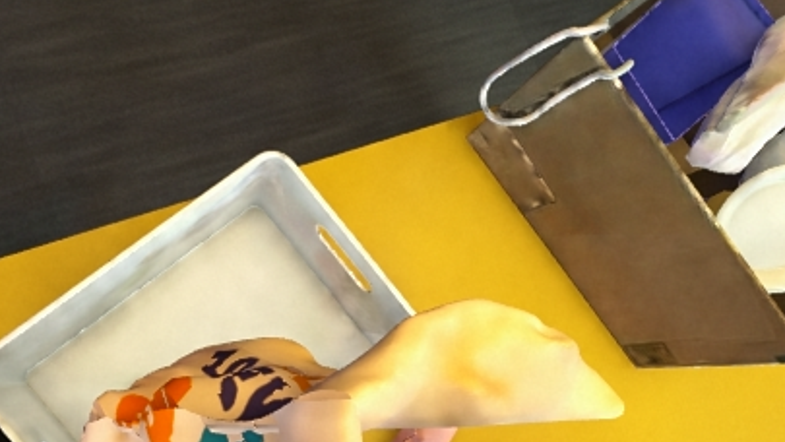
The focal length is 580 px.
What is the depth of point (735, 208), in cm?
73.1
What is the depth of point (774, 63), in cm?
66.3
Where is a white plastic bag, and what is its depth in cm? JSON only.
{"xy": [772, 92], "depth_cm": 64.0}
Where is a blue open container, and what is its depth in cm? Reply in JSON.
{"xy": [708, 39], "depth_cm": 78.3}
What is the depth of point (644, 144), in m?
0.661
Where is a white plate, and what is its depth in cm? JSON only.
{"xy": [770, 210], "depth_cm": 72.9}
